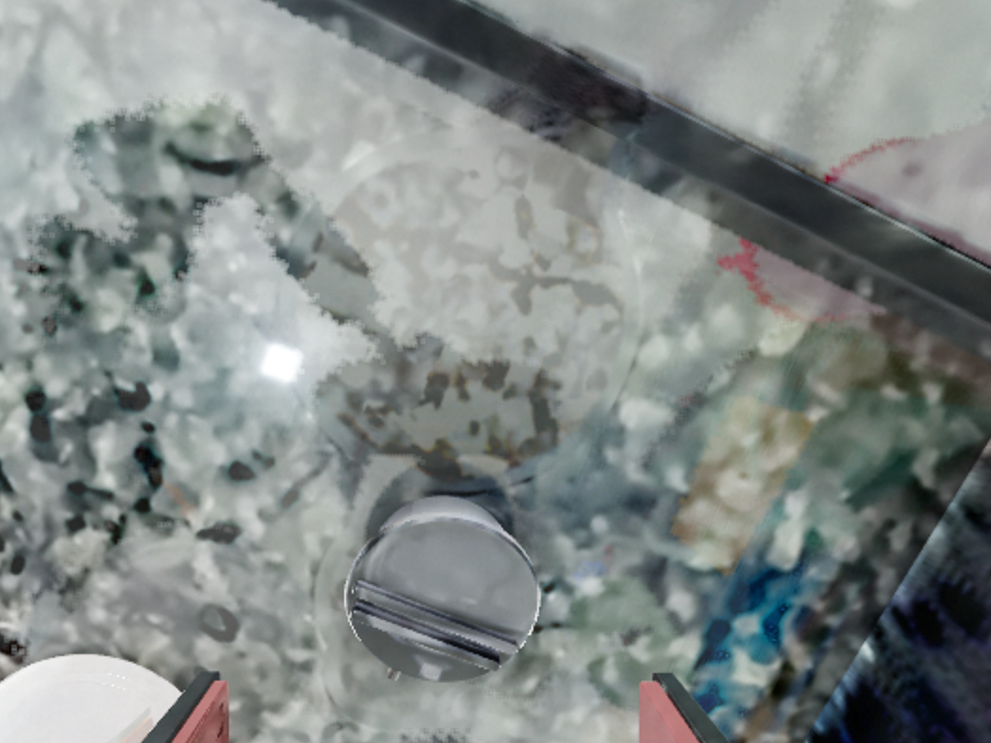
### Which direction, left or right, aligns the end effector with the spot at column 929, row 728?
right

### How far ahead of the fingertips, along the gripper's axis, is the spot at column 929, row 728? Use inches. Digits only.
1.5

